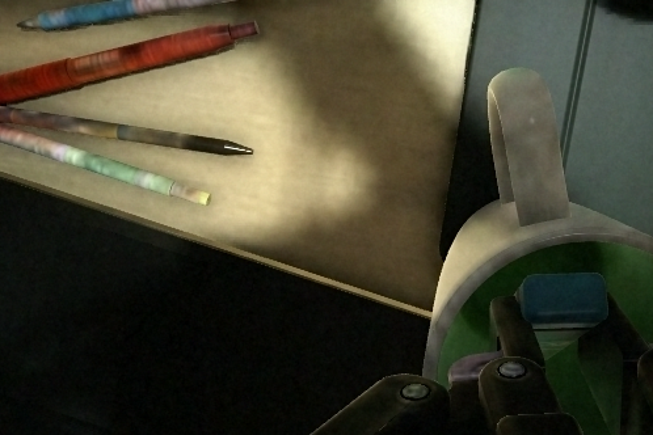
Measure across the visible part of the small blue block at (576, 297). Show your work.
Physical size ≈ 1.9 cm
Opposite edges: (528, 322), (605, 283)
Size in pixels = √((605 - 528)² + (322 - 283)²) = 86 px
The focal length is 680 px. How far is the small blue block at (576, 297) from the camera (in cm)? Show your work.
Distance = focal length × physical size / size in pixels = 680 × 1.9 / 86 = 15.0 cm
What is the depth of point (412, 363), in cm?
33.1
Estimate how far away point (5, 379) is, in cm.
34.1
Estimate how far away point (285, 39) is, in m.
0.326
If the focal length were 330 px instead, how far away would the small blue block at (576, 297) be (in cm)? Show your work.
Distance = focal length × physical size / size in pixels = 330 × 1.9 / 86 = 7.3 cm
